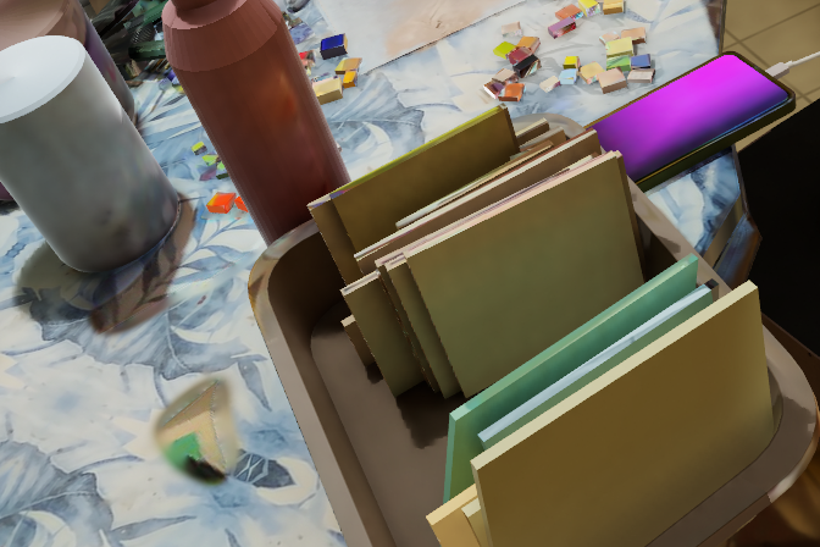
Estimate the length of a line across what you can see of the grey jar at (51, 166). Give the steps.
Actual size ~ 10.2 cm
Endpoints: (9, 193), (128, 117)
Size in the image = sqrt((128 - 9)**2 + (193 - 117)**2) = 141 px
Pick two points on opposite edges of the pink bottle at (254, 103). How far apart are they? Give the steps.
Actual size ~ 7.6 cm
Endpoints: (205, 130), (308, 75)
Size in the image = sqrt((308 - 205)**2 + (130 - 75)**2) = 117 px
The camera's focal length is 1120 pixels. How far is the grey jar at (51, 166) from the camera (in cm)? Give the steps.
Depth = focal length * actual size / size in the image = 1120 * 10.2 / 141 = 81.0 cm
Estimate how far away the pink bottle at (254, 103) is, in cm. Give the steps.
Depth = focal length * actual size / size in the image = 1120 * 7.6 / 117 = 72.8 cm
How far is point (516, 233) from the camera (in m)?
0.628
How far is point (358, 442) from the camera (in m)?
0.691
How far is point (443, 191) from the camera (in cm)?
70.4
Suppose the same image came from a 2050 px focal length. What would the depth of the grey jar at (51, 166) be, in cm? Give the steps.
Depth = focal length * actual size / size in the image = 2050 * 10.2 / 141 = 148.3 cm
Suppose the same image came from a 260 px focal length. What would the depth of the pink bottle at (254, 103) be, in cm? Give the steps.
Depth = focal length * actual size / size in the image = 260 * 7.6 / 117 = 16.9 cm
